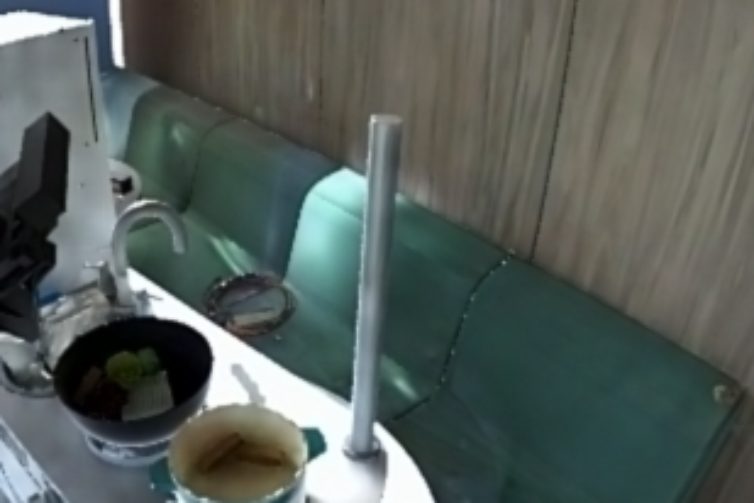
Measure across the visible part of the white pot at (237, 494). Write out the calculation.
Actual size ≈ 13.2 cm
Opposite edges: (171, 439), (304, 499)
Size in the image = √((304 - 171)² + (499 - 439)²) = 146 px
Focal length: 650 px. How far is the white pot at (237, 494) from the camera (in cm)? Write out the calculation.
Distance from the camera = focal length × actual size / size in the image = 650 × 13.2 / 146 = 58.8 cm
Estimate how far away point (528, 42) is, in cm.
155.7
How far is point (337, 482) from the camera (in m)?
0.642
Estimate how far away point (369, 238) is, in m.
0.529
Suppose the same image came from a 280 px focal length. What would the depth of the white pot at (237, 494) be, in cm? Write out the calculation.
Distance from the camera = focal length × actual size / size in the image = 280 × 13.2 / 146 = 25.3 cm
